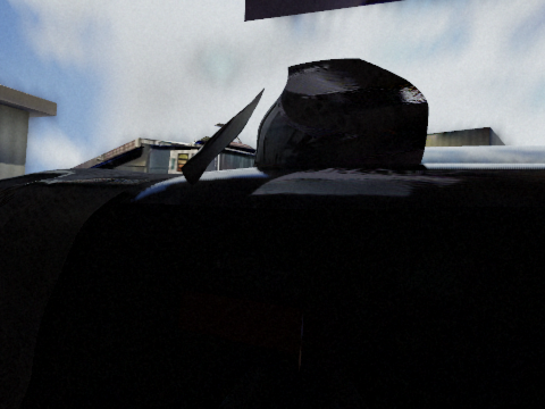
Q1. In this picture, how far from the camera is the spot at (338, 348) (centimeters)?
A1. 12.2

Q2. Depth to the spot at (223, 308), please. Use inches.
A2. 5.7

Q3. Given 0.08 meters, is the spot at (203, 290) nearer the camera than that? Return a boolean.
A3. false

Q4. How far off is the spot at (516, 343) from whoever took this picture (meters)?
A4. 0.096

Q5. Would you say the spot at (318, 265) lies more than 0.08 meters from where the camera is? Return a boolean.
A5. true

